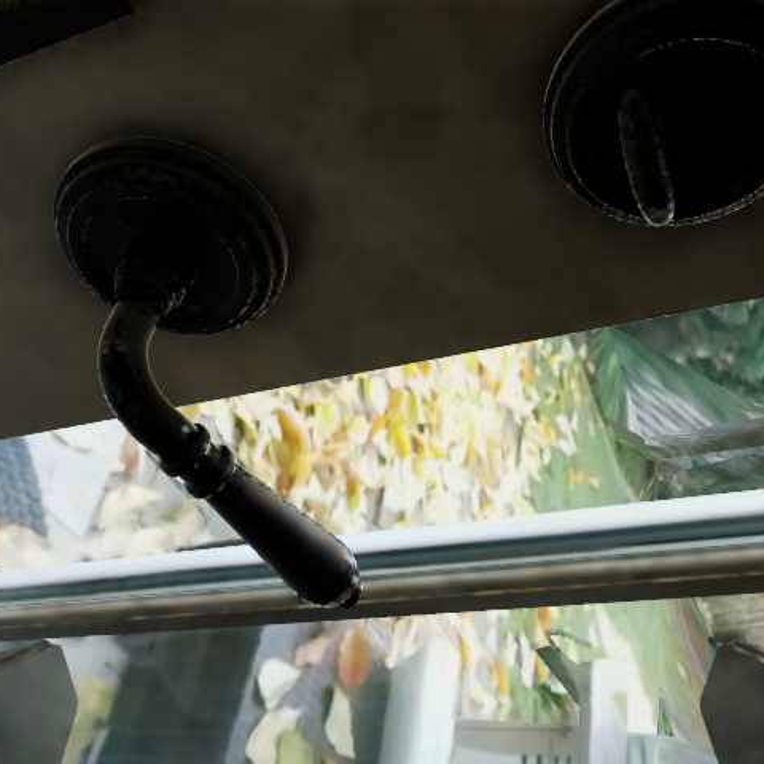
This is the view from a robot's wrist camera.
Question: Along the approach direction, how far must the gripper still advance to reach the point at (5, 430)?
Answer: Still 21.0 cm.

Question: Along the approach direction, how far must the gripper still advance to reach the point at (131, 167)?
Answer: Still 15.6 cm.

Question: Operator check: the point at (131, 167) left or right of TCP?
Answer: From what I can see, left.

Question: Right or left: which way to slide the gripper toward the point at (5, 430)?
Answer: From what I can see, left.

